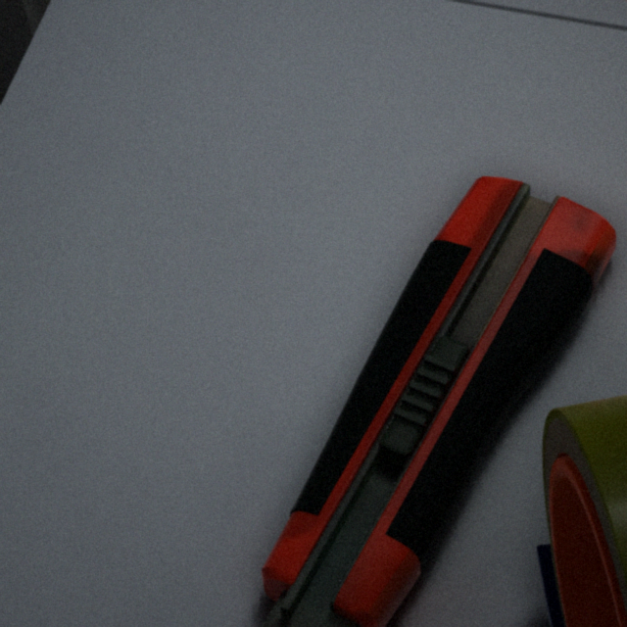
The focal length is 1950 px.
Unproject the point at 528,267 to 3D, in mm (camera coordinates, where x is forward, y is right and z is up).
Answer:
(472, 52, 11)

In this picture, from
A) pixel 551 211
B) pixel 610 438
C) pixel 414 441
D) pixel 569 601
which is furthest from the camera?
pixel 551 211

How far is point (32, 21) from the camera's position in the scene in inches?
22.73

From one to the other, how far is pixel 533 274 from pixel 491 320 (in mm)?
17

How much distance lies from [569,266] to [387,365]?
0.170 ft

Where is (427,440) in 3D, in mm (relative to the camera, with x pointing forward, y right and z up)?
(447, 26, -29)

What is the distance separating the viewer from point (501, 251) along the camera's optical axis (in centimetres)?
48.2

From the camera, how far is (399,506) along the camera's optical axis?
0.439 m

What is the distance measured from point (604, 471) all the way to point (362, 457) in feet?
0.326

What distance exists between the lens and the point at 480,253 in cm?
47.5

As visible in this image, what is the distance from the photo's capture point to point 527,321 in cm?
46.4

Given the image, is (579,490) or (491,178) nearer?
(579,490)

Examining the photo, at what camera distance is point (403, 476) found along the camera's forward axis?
1.458 feet

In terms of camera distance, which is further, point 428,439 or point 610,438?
point 428,439

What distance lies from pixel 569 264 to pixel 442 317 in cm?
3.5

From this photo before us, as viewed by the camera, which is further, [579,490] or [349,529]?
[349,529]

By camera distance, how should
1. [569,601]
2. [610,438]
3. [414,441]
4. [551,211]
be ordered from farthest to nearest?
[551,211] > [414,441] > [569,601] > [610,438]

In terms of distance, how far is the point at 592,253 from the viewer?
476 millimetres

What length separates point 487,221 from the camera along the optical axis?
1.577 feet

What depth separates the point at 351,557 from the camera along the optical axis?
17.28 inches

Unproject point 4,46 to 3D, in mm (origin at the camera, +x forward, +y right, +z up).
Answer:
(640, -101, 87)

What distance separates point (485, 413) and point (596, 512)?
0.092 meters

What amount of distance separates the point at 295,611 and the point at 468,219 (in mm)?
111
